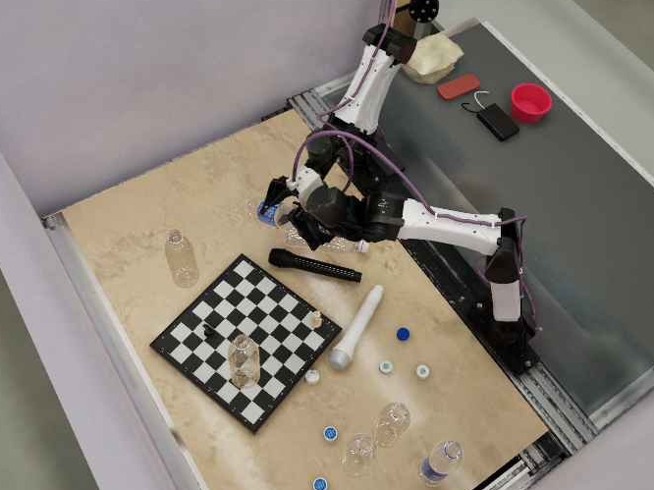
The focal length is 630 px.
distance camera to the black microphone near [290, 259]:
155 cm
the spot at [340, 144] rearward offset from the small clear bottle near [354, 449]:
25 cm
the black microphone near [290, 259] to the small clear bottle near [354, 449] straight line:
51 cm
the spot at [451, 32] camera distance:
203 cm
range to the spot at [221, 99]:
170 cm
which farther the spot at [242, 158] vs the spot at [394, 70]:
The spot at [242, 158]
est. distance the spot at [451, 32] to the spot at [66, 235]:
132 cm
the spot at [354, 182] camera distance:
172 cm
